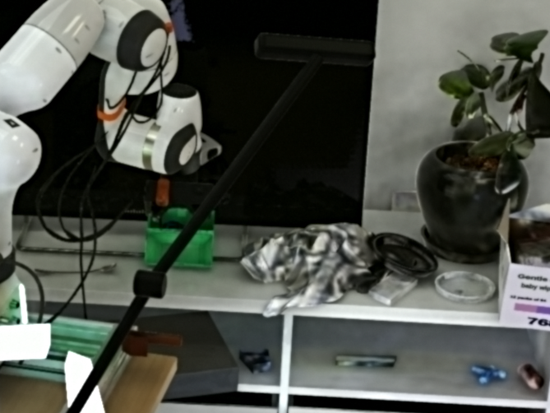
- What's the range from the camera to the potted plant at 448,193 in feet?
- 10.1 feet.
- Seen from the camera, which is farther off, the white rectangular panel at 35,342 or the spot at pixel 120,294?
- The spot at pixel 120,294.
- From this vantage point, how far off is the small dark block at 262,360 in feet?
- 10.1 feet.
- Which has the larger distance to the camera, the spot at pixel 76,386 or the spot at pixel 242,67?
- The spot at pixel 242,67.
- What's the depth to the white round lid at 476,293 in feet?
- 9.9 feet.
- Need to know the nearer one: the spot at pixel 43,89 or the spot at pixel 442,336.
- The spot at pixel 43,89.
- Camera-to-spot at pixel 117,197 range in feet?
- 10.3 feet.
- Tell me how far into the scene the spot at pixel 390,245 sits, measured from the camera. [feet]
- 10.2 feet.
